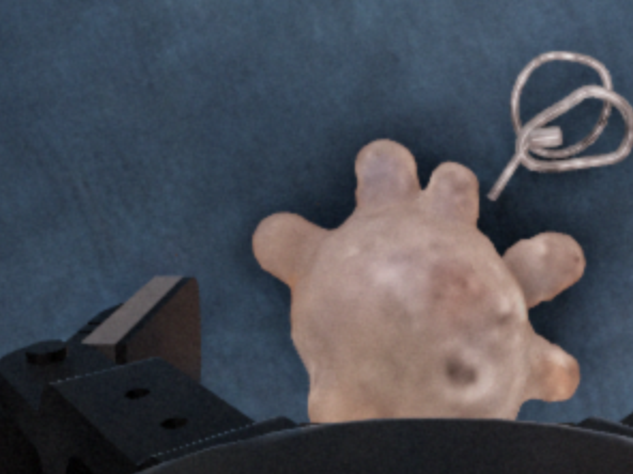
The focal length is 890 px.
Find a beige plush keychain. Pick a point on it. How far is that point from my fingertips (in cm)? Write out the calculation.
Where the fingertips would meet: at (436, 319), depth ≈ 16.6 cm
Beige plush keychain: at (373, 346), depth ≈ 19.8 cm
Ahead = object depth − fingertip depth = 19.8 − 16.6 = 3.2 cm
Right of the fingertips ≈ -1.4 cm
Down from the fingertips ≈ 1.4 cm
Straight-line distance = √(ahead² + right² + down²) = √(3.2² + (-1.4)² + 1.4²) = 3.8 cm
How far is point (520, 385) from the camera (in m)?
0.21
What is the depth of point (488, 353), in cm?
19.9
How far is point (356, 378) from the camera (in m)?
0.20
